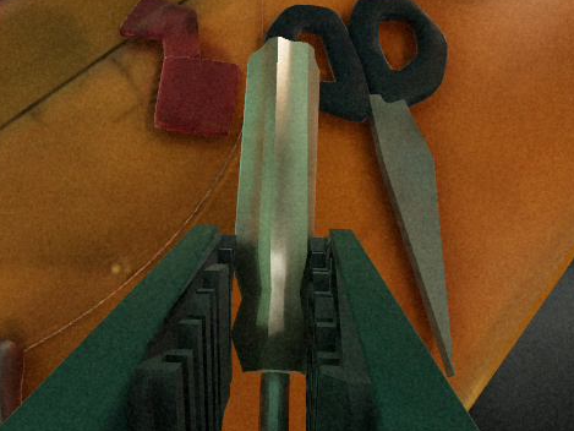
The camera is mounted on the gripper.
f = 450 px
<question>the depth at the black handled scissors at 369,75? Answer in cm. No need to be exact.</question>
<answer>16</answer>
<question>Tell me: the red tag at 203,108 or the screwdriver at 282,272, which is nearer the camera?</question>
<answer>screwdriver</answer>
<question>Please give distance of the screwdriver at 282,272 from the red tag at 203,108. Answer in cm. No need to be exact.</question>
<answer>10</answer>
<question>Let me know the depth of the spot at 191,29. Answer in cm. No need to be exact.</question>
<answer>17</answer>
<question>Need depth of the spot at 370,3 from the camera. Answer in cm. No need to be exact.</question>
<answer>18</answer>
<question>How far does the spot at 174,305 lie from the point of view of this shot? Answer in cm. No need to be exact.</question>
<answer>5</answer>
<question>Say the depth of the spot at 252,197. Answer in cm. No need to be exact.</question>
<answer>8</answer>
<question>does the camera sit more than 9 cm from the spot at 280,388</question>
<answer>no</answer>
